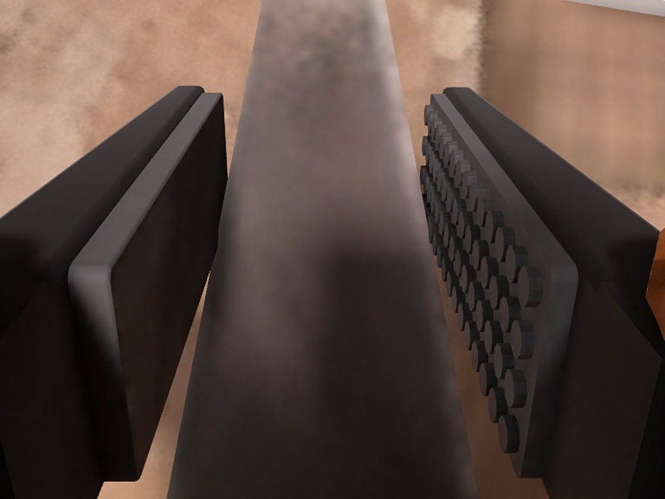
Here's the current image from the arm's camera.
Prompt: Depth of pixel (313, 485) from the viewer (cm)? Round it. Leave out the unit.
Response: 9

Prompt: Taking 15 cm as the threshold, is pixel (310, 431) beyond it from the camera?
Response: no

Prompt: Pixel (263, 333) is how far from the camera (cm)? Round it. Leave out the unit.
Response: 10

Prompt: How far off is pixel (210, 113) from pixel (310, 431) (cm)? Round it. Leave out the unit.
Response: 5

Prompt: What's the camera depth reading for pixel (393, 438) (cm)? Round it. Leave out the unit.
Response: 9

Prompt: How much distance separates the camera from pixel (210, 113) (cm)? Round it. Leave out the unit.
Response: 9

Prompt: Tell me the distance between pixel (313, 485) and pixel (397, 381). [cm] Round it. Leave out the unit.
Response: 2

